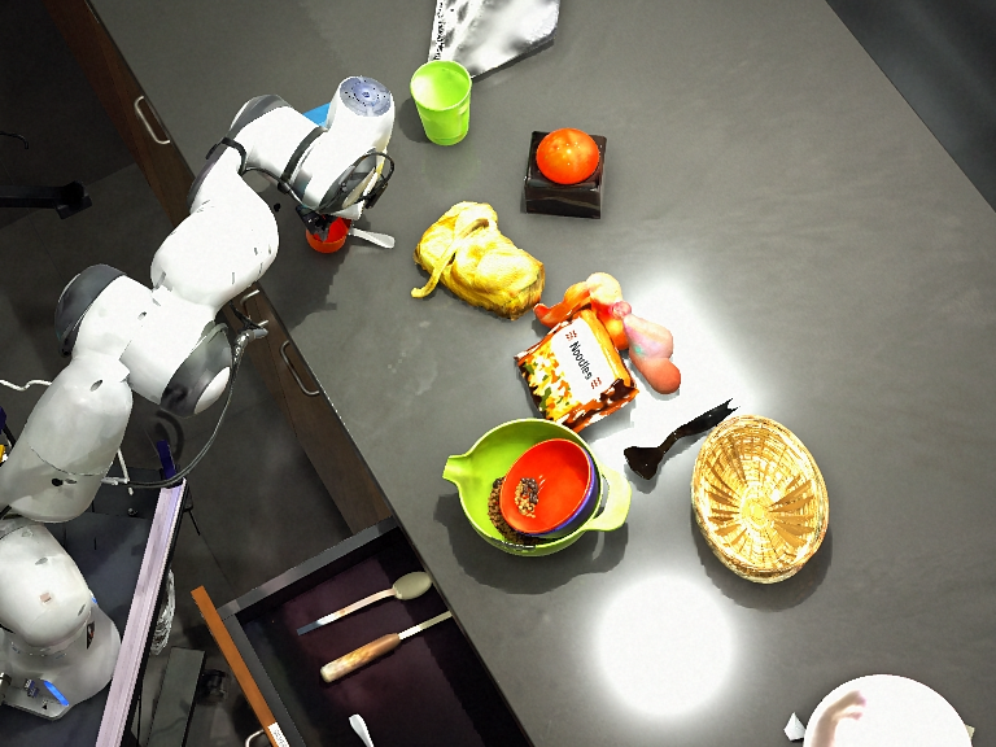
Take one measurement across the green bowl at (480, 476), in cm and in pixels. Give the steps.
Actual span ≈ 19.2 cm
Edge pixels: (473, 528), (594, 455)
Span in the image = √((594 - 473)² + (528 - 455)²) = 141 px
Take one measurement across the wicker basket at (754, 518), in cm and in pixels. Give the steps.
Actual span ≈ 17.5 cm
Edge pixels: (701, 523), (816, 465)
Span in the image = √((816 - 701)² + (523 - 465)²) = 129 px
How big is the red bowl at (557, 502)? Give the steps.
Actual span ≈ 14.0 cm
Edge pixels: (508, 523), (583, 448)
Span in the image = √((583 - 508)² + (523 - 448)²) = 106 px
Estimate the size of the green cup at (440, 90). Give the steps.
Actual span ≈ 12.8 cm
Edge pixels: (440, 59), (440, 144)
Span in the image = 144 - 59 = 85 px
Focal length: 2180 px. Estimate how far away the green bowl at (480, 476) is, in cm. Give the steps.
Distance = focal length · actual span / span in the image = 2180 · 19.2 / 141 = 296.9 cm
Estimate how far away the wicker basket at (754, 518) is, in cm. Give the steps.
Distance = focal length · actual span / span in the image = 2180 · 17.5 / 129 = 295.7 cm
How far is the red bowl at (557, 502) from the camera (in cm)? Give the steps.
Distance = focal length · actual span / span in the image = 2180 · 14.0 / 106 = 287.9 cm
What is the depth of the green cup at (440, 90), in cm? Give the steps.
Distance = focal length · actual span / span in the image = 2180 · 12.8 / 85 = 328.3 cm
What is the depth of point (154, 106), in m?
3.272
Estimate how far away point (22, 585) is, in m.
2.567
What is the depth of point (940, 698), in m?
2.750
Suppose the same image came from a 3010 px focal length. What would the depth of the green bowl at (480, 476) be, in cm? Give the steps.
Distance = focal length · actual span / span in the image = 3010 · 19.2 / 141 = 409.9 cm
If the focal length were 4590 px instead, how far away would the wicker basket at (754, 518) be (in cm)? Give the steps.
Distance = focal length · actual span / span in the image = 4590 · 17.5 / 129 = 622.7 cm
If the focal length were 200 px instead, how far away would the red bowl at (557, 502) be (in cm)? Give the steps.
Distance = focal length · actual span / span in the image = 200 · 14.0 / 106 = 26.4 cm
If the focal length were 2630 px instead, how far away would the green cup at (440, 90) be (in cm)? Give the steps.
Distance = focal length · actual span / span in the image = 2630 · 12.8 / 85 = 396.0 cm
